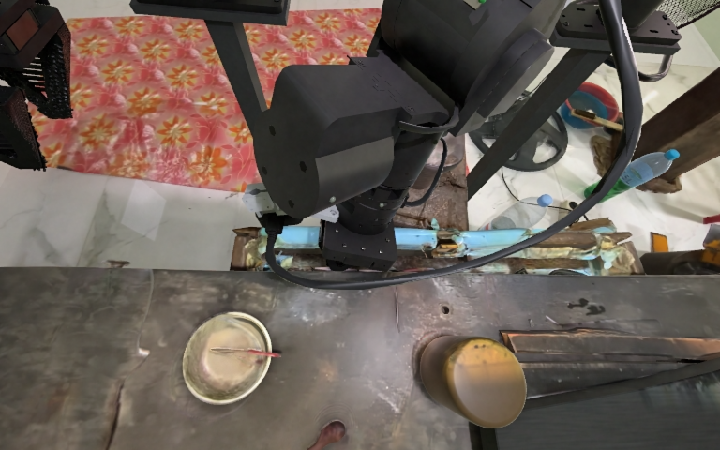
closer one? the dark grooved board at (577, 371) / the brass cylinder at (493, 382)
brass cylinder

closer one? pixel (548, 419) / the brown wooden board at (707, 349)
pixel (548, 419)

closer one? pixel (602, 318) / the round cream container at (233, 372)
round cream container at (233, 372)

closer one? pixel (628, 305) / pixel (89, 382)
pixel (89, 382)

